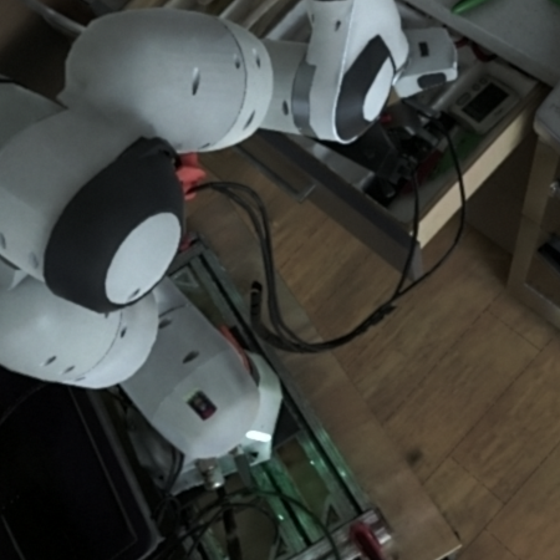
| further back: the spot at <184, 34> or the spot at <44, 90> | The spot at <44, 90> |
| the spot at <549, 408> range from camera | 1.84 m |
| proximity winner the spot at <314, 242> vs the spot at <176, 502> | The spot at <176, 502> |
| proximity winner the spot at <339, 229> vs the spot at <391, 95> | The spot at <391, 95> |
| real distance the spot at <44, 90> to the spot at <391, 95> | 1.64 m |
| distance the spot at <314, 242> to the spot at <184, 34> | 1.48 m |
